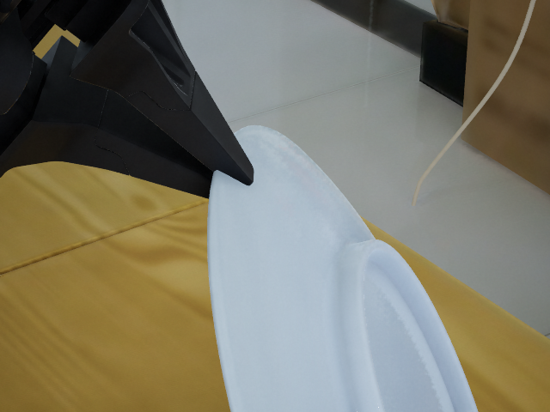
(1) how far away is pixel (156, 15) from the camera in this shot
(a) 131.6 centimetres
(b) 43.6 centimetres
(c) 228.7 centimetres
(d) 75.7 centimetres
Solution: (b) 43.6 centimetres
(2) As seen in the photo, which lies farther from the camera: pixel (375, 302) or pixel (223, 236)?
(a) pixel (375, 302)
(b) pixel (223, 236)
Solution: (a) pixel (375, 302)
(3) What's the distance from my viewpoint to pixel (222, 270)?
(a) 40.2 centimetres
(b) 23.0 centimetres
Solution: (a) 40.2 centimetres
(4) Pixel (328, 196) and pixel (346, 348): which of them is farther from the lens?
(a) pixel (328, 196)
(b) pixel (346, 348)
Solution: (a) pixel (328, 196)
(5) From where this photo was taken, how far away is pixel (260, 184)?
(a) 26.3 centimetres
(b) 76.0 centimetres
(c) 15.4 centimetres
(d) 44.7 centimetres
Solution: (d) 44.7 centimetres
